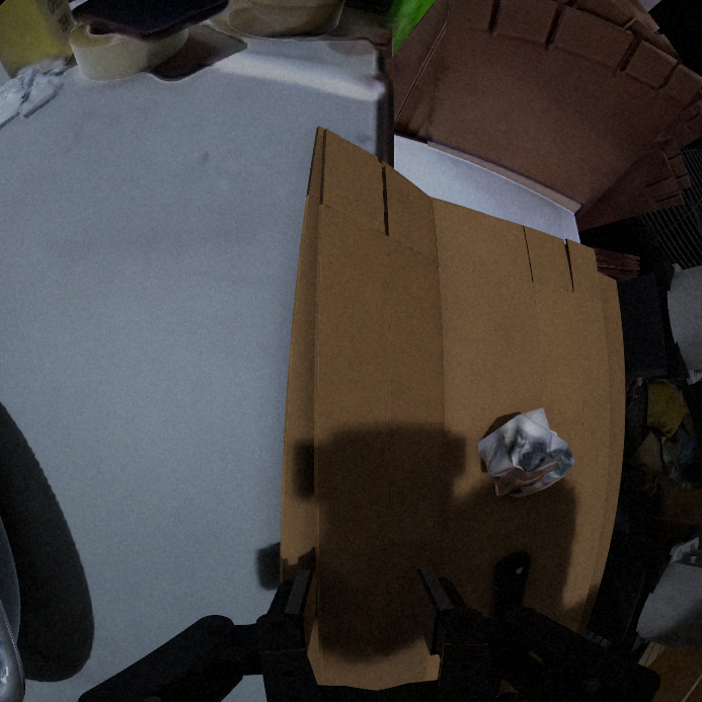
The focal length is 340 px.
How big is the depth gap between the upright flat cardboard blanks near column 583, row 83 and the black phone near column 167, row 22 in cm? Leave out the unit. 5.4
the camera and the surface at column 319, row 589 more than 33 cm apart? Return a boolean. false
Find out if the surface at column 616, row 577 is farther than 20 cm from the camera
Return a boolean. true
